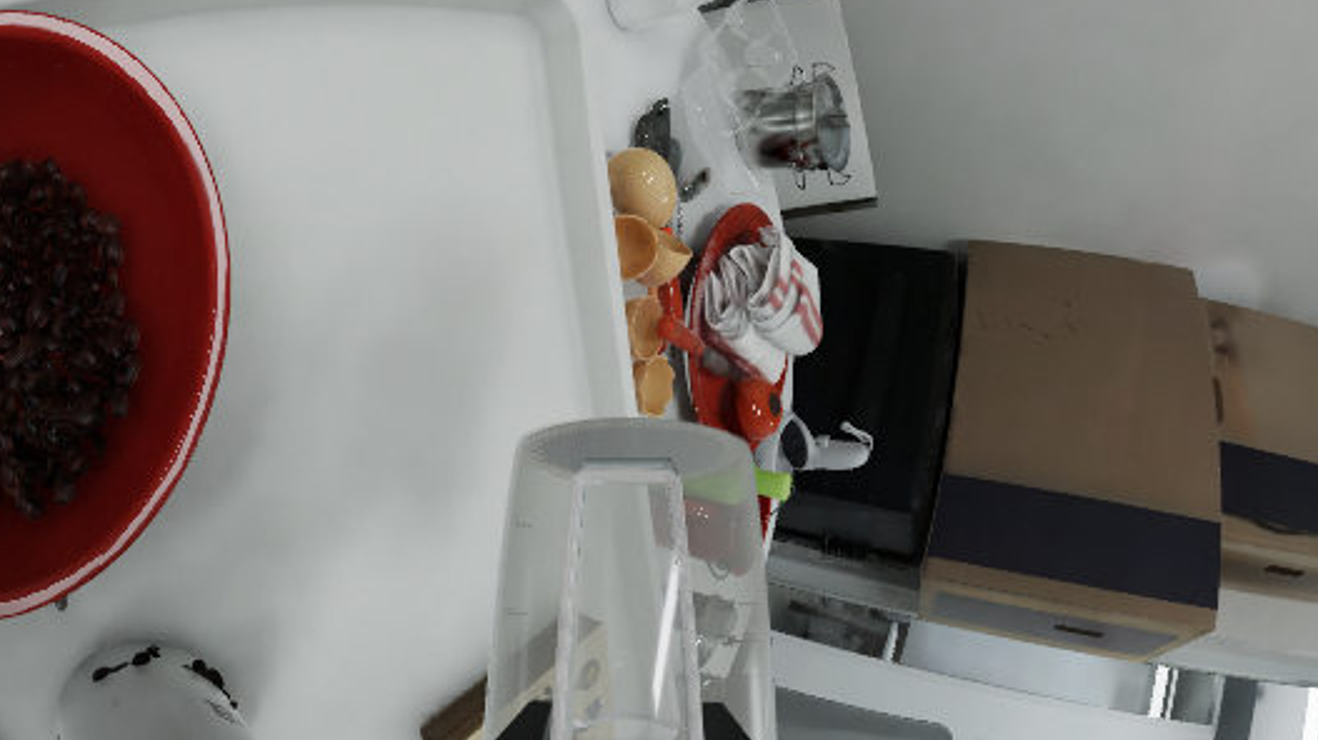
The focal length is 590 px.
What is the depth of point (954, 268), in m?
1.111
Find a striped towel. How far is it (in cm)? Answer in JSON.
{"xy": [786, 291], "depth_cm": 49.3}
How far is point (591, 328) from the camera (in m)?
0.372
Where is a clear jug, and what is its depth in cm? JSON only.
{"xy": [646, 583], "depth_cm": 9.1}
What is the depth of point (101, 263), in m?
0.135
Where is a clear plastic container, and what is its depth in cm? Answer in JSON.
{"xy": [734, 66], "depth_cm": 46.1}
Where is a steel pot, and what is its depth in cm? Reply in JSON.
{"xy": [774, 138], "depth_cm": 51.2}
